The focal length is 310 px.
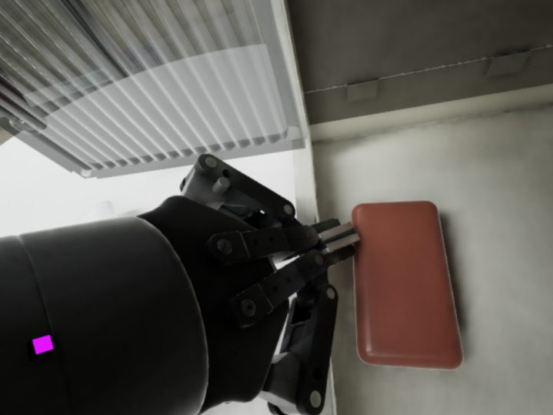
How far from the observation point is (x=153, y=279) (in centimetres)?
8.2

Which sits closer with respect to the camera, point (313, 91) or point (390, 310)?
point (390, 310)

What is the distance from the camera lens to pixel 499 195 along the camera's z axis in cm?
22.4

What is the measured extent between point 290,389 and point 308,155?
15.5cm

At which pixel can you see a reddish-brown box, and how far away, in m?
[401,306], 0.174 m

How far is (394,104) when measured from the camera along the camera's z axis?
242mm

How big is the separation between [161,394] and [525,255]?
23.1cm

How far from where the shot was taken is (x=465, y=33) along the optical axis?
19.1cm

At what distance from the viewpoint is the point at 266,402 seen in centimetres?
20.6

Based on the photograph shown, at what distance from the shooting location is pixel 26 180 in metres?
0.355

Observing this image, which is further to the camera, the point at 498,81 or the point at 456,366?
the point at 498,81

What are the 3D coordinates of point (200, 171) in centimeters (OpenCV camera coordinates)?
(-3.5, -1.7, 14.4)

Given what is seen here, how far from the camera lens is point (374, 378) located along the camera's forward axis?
0.632ft

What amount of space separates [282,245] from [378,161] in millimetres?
150

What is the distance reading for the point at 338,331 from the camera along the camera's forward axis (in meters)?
0.209

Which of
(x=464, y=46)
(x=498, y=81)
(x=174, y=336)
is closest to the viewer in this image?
(x=174, y=336)

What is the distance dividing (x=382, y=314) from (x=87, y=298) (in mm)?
152

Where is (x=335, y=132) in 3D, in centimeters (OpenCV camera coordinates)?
(5.2, -6.5, 27.0)
